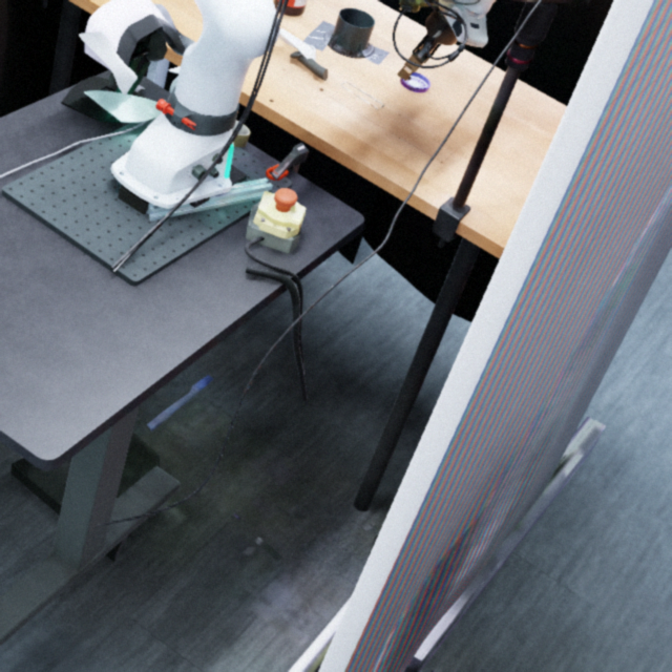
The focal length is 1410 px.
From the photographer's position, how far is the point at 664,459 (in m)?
3.650

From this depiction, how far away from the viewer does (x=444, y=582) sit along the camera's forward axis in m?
2.395

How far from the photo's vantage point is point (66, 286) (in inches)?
88.73

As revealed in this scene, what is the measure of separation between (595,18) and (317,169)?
943mm

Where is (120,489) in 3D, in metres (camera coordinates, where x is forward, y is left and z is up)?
(3.035, 0.465, -0.332)

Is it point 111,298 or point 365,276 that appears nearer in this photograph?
point 111,298

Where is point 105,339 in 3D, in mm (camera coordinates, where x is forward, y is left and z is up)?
(2186, 358, -6)

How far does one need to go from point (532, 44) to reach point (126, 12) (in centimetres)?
71.7

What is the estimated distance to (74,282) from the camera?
2.264 meters

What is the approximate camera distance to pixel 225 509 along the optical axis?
3.125 m

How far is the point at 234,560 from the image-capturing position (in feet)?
9.932

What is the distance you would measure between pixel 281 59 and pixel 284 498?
982mm

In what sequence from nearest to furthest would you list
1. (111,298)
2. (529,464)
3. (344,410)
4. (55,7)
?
(111,298)
(529,464)
(55,7)
(344,410)

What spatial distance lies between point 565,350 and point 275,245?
58.2 cm

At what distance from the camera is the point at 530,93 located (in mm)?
3097

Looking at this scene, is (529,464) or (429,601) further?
(529,464)

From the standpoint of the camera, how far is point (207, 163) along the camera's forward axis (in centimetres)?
243.2
